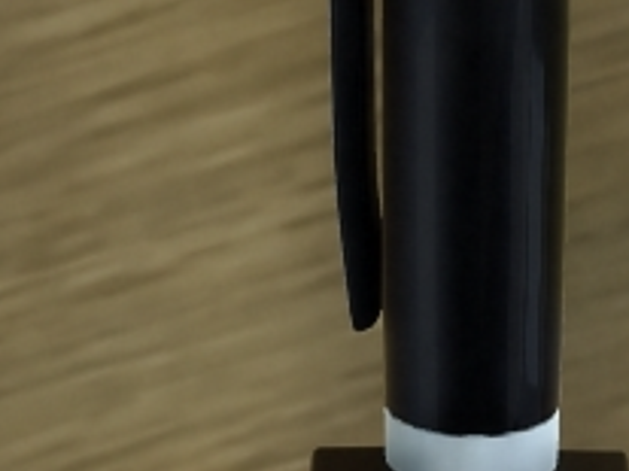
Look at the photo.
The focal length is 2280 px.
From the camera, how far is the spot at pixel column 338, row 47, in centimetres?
15.4 cm
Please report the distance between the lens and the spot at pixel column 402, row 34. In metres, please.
0.150 m
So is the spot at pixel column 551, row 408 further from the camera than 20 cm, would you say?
no
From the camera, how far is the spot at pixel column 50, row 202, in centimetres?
21.6 cm
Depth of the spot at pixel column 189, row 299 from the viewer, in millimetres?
218 mm
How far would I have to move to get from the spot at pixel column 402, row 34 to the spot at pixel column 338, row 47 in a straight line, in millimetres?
5 mm
